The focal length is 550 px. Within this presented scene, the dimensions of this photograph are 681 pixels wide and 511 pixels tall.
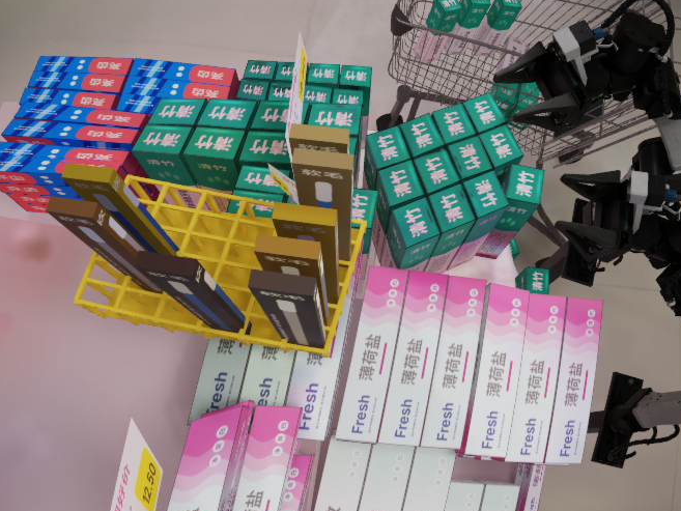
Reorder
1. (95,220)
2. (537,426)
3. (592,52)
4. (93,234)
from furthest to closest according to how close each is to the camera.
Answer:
1. (537,426)
2. (592,52)
3. (93,234)
4. (95,220)

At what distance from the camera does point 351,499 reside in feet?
2.20

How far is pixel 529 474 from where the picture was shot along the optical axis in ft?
2.77

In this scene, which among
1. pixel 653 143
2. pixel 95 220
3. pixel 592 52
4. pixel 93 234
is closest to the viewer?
pixel 95 220

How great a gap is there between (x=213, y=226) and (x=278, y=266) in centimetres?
25.0

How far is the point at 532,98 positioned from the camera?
130.0cm

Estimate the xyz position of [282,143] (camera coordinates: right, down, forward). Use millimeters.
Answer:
(-73, -141, 679)

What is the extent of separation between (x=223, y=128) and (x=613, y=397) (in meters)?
1.00

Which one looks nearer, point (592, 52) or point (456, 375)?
point (592, 52)

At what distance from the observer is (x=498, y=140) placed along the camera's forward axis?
680 millimetres

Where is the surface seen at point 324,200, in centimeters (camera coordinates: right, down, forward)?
(-1.2, -4.3, 42.6)

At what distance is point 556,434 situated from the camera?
0.65 m

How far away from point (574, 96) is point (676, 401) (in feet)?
1.93

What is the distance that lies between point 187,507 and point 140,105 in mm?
728

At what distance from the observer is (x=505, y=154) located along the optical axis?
0.67 meters

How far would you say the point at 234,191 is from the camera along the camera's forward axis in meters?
0.66

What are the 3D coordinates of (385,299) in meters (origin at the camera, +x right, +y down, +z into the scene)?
(0.057, 0.056, 0.704)

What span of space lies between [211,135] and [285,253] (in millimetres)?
389

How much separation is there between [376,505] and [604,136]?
0.94 m

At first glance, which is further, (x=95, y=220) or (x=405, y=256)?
(x=405, y=256)

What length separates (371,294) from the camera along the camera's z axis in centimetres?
70.6

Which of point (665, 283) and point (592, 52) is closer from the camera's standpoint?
point (592, 52)

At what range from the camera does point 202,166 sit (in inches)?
27.61
